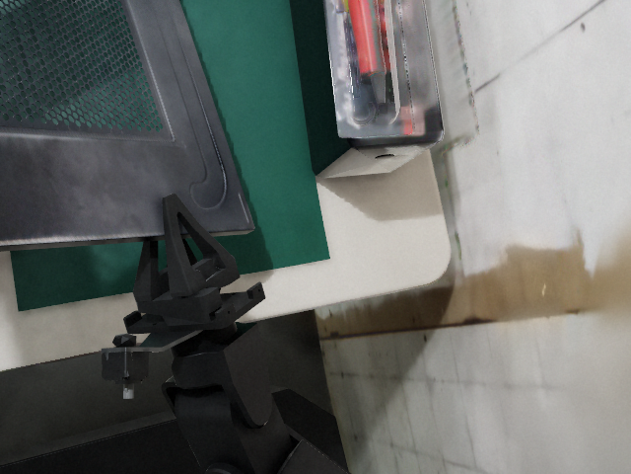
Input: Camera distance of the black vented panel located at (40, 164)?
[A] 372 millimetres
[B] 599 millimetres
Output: B
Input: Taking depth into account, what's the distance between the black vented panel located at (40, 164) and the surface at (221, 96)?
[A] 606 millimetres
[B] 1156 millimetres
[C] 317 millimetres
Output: C
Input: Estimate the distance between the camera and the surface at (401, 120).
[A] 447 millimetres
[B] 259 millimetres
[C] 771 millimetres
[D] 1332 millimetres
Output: C
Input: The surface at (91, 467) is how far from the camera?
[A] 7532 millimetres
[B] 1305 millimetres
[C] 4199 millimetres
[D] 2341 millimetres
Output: B
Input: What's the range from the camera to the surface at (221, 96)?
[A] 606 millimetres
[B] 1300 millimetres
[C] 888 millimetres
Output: C
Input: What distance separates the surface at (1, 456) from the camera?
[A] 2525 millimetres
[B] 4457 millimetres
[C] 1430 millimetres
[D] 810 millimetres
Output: C
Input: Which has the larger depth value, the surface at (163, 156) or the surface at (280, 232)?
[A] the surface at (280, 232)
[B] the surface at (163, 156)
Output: A
